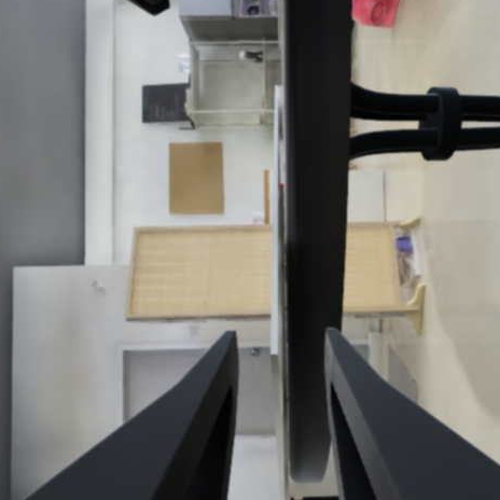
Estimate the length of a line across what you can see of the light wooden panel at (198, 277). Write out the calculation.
Actual span ≈ 51.9 cm
Opposite edges: (197, 225), (199, 322)
Apparent span = sqrt((199 - 197)^2 + (322 - 225)^2) = 97 px
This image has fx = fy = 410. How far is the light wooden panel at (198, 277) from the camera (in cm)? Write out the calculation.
Depth = focal length * actual span / apparent span = 410 * 51.9 / 97 = 219.4 cm
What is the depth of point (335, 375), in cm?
9.4
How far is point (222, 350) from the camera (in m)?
0.097
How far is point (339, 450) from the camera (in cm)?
9.6
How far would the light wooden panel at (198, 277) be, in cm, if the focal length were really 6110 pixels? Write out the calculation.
Depth = focal length * actual span / apparent span = 6110 * 51.9 / 97 = 3269.2 cm
